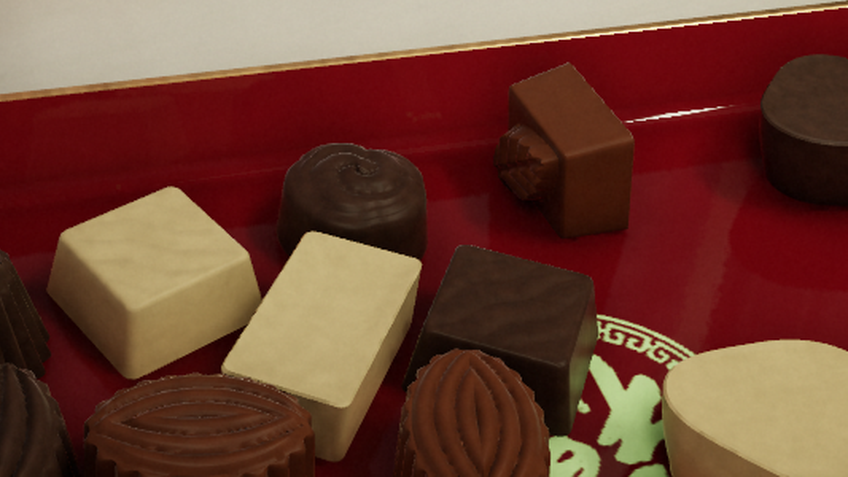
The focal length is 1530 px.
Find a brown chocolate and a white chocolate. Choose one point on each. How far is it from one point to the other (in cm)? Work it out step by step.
Brown chocolate: at (581, 148), depth ≈ 27.3 cm
White chocolate: at (304, 350), depth ≈ 24.0 cm
Offset across the image ≈ 5.8 cm
Depth offset = 27.3 - 24.0 = 3.3 cm
Total distance = √(offset across the image² + depth offset²) = √(5.8² + 3.3²) = 6.7 cm
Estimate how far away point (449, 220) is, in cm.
28.8
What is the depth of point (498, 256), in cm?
25.9
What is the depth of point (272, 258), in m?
0.277
